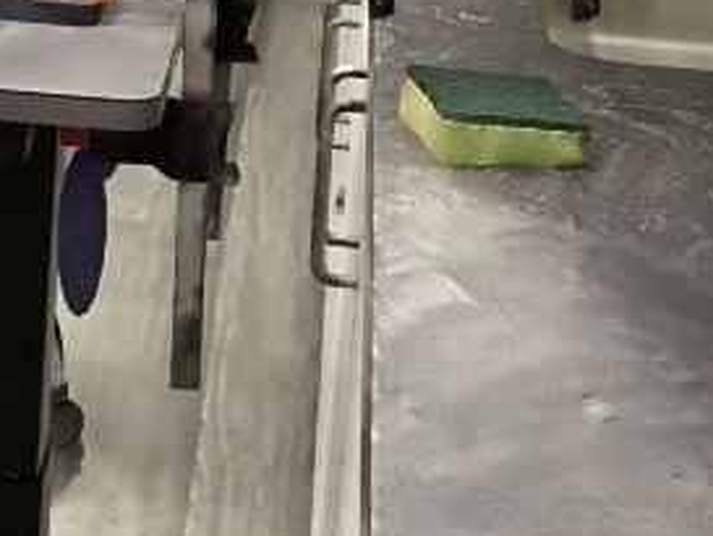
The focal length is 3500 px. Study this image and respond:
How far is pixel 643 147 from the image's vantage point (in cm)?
157.5

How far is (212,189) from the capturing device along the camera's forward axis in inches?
87.85

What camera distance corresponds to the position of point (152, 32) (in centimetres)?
189.4

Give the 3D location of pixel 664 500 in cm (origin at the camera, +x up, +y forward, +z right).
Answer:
(-7.6, 114.7, 10.1)

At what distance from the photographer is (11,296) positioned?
2.059m

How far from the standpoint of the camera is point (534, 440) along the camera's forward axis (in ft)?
3.909

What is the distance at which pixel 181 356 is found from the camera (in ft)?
6.466

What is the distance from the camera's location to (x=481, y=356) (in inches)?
50.09

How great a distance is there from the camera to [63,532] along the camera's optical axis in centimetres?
341.3

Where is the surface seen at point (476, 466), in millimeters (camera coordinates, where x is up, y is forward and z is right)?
(-66, 1162, 40)

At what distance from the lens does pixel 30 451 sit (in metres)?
2.087
